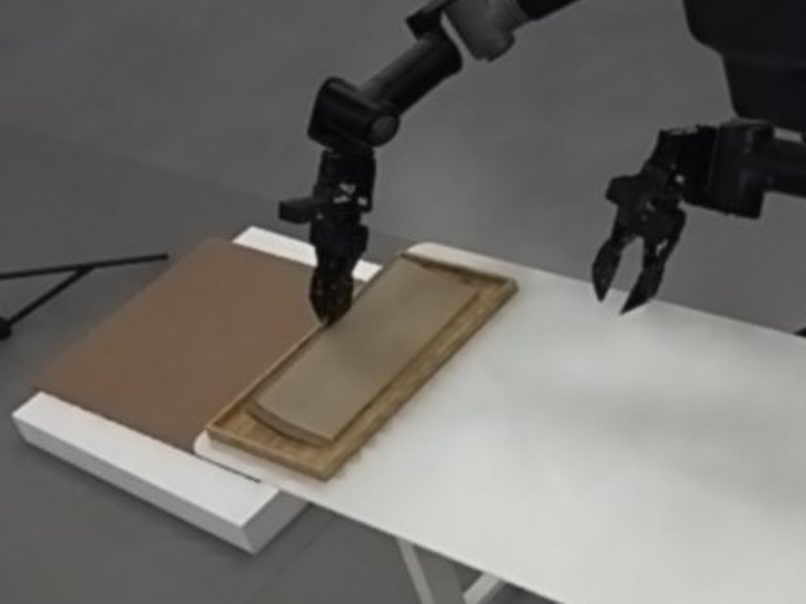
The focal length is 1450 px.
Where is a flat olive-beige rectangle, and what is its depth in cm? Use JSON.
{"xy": [396, 306], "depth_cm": 243.8}
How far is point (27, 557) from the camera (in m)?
3.375
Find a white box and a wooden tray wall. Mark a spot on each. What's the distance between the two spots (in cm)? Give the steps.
White box: at (170, 490), depth ≈ 331.3 cm
Wooden tray wall: at (426, 371), depth ≈ 231.3 cm
Gap in the image plane ≈ 76.1 cm
Depth gap = 331.3 - 231.3 = 100.0 cm
Straight-line distance = sqrt(gap in the image plane^2 + depth gap^2) = sqrt(76.1^2 + 100.0^2) = 125.7 cm
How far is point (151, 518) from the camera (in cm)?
339.5
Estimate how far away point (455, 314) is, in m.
2.424
